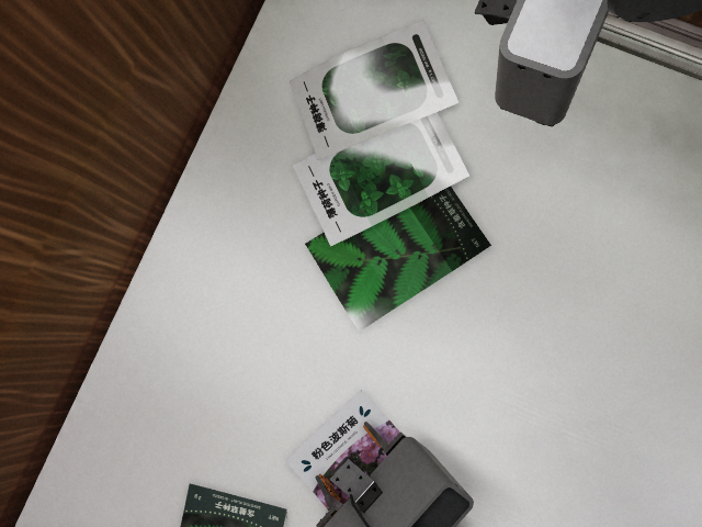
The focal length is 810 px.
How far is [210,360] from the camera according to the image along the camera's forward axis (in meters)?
0.92

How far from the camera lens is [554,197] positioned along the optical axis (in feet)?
2.95

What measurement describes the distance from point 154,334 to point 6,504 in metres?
0.26

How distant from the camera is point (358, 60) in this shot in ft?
3.08

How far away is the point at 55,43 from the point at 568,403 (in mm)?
614

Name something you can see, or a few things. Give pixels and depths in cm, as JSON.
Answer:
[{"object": "green leaf seed packet", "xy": [449, 239], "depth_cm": 90.2}, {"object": "green sprout seed packet", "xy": [381, 91], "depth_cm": 93.0}]

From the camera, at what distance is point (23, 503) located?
96.6 centimetres

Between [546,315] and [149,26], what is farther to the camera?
[546,315]

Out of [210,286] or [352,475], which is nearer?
[352,475]

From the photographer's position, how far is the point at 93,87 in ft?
2.40

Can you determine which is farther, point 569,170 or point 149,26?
point 569,170

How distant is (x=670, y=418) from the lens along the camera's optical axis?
0.86m

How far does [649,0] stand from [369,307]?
629mm

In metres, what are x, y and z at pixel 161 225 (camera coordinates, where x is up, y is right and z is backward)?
(0.044, -0.222, -0.946)

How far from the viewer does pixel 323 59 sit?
94.9cm

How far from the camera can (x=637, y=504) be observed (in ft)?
2.79

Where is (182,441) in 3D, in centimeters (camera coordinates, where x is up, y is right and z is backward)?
(-20.1, -19.0, -91.3)

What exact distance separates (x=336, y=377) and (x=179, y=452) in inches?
7.78
